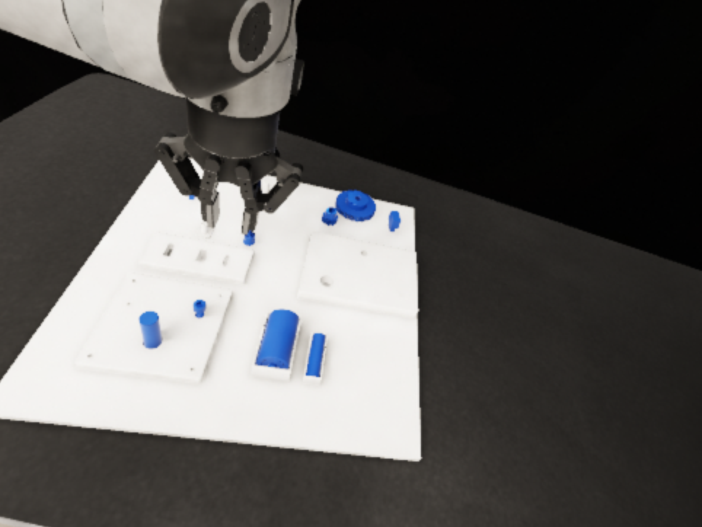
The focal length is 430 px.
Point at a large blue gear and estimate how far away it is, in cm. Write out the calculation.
Position in the image: (364, 208)
Edge pixels: (335, 201), (375, 211)
Size in the image = sqrt((375 - 335)^2 + (211 - 201)^2) = 41 px
Real size ≈ 6.3 cm
Depth = focal length * real size / size in the image = 430 * 6.3 / 41 = 66.1 cm
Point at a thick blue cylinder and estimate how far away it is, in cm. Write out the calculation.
Position in the image: (289, 322)
Edge pixels: (272, 366), (284, 308)
Size in the image = sqrt((284 - 272)^2 + (366 - 308)^2) = 59 px
Real size ≈ 6.1 cm
Depth = focal length * real size / size in the image = 430 * 6.1 / 59 = 44.5 cm
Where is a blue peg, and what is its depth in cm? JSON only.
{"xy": [150, 339], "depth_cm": 41.5}
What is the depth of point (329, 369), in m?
0.472
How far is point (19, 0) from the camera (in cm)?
19.7
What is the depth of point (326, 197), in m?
0.669
